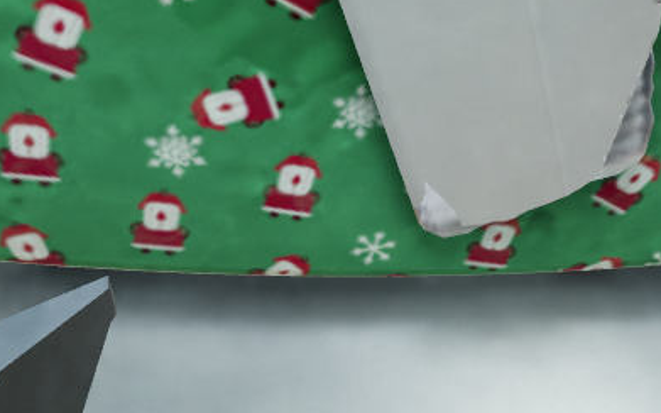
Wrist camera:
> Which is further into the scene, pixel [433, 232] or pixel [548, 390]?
pixel [548, 390]
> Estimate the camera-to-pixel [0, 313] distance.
10.7 inches
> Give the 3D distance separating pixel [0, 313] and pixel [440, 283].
5.4 inches
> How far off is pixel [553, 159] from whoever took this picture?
8.6 inches
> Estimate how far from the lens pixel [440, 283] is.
11.6 inches
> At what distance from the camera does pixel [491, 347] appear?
11.2 inches
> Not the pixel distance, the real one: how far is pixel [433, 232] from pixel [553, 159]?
1.6 inches
